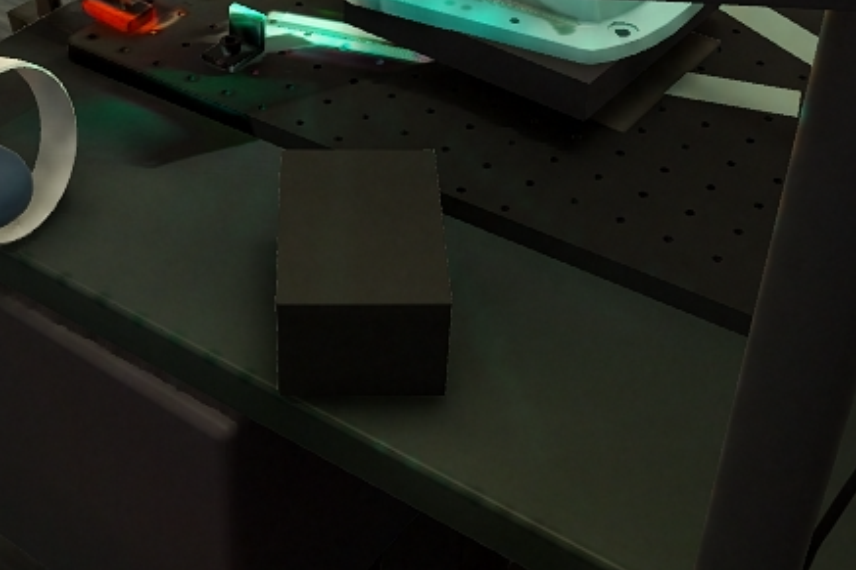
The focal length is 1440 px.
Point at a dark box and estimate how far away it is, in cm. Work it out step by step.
Pixel: (343, 332)
Edge pixels: (276, 273), (448, 273)
Span in pixels = 448 - 276 = 172 px
True span ≈ 7.3 cm
Depth = focal length · true span / span in pixels = 1440 · 7.3 / 172 = 61.1 cm
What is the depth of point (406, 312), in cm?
59.6
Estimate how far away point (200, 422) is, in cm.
65.1
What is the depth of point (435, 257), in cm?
61.7
